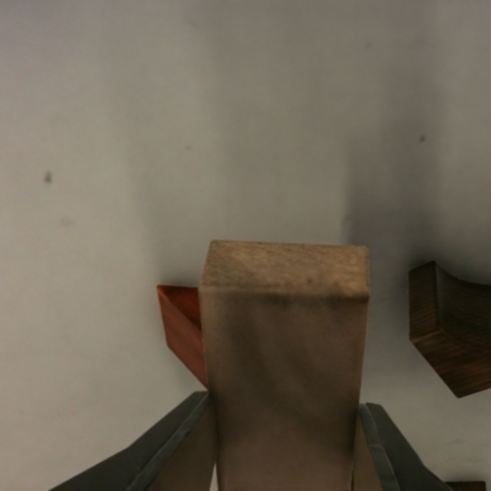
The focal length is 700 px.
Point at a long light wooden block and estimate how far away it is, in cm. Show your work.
Pixel: (270, 362)
Edges: (205, 365), (362, 365)
Size in pixels = 362 - 205 = 157 px
True size ≈ 3.0 cm
Distance from the camera = focal length * true size / size in pixels = 700 * 3.0 / 157 = 13.4 cm
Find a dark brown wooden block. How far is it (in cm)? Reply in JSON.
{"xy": [476, 316], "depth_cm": 20.8}
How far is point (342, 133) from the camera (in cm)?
19.3
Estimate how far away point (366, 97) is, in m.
0.185
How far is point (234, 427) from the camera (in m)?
0.145
